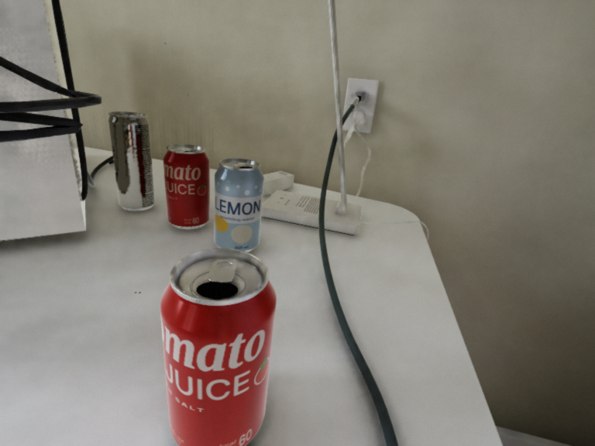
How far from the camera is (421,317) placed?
35.1cm

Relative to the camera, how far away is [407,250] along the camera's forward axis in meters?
0.506

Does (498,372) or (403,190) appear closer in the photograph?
(403,190)

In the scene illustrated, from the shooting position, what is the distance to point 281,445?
8.23 inches

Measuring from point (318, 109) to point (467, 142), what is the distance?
34.2 centimetres

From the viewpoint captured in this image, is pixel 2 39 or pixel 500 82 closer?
pixel 2 39

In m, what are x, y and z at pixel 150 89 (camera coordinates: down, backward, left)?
(-0.343, -0.787, 0.377)

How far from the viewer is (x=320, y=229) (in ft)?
1.442

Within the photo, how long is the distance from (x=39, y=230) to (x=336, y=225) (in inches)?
16.42

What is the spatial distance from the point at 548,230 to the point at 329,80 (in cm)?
61.5

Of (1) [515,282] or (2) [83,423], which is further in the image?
(1) [515,282]

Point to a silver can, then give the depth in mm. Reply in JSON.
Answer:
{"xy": [124, 138], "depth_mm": 472}

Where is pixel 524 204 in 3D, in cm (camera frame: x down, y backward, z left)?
(-4.4, -70.5, -52.3)

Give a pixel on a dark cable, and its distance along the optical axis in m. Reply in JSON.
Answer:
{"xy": [373, 389], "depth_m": 0.244}

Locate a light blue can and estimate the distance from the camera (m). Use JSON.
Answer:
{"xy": [239, 204], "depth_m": 0.398}

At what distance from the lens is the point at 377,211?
66.2 cm

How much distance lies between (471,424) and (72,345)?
0.333 metres

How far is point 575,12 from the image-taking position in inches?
22.28

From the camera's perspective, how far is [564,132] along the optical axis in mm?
638

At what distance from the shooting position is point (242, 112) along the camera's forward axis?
76.1 centimetres

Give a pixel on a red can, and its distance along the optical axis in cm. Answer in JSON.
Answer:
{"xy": [230, 381], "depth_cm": 16.6}
